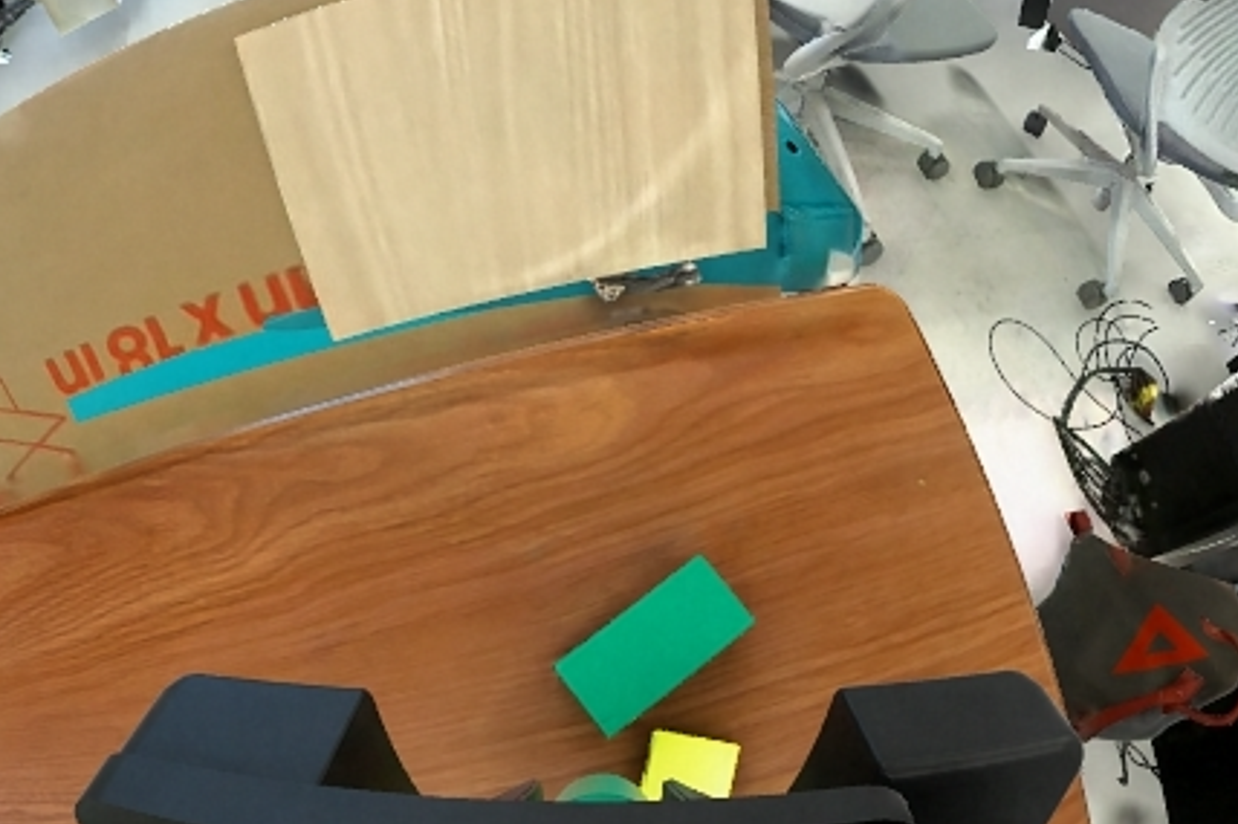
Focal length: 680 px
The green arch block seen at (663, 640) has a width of 28 mm.
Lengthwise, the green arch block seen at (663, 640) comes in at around 59 mm.
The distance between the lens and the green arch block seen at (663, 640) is 207 mm.
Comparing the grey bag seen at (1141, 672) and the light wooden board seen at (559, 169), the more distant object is the grey bag.
